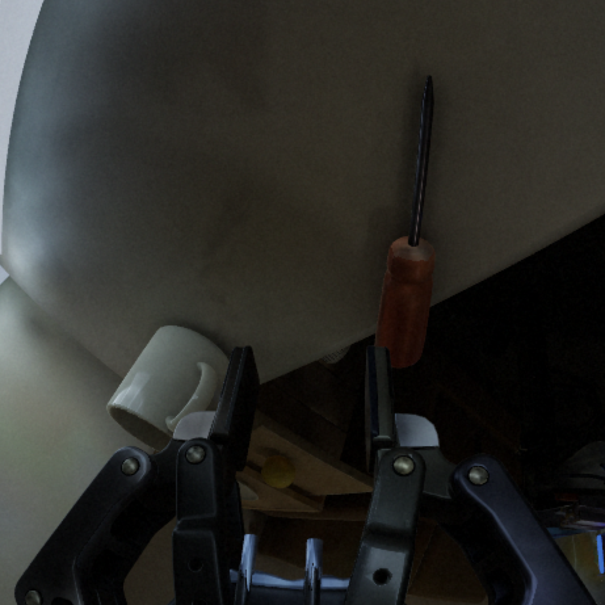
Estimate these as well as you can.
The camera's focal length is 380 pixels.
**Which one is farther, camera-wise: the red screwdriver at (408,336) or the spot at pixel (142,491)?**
the red screwdriver at (408,336)

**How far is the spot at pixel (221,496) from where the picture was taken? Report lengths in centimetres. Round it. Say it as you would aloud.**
eight centimetres

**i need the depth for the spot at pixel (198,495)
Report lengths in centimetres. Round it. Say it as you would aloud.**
eight centimetres

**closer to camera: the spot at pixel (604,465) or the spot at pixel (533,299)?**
the spot at pixel (604,465)

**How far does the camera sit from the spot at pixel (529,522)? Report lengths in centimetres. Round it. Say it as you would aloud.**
seven centimetres

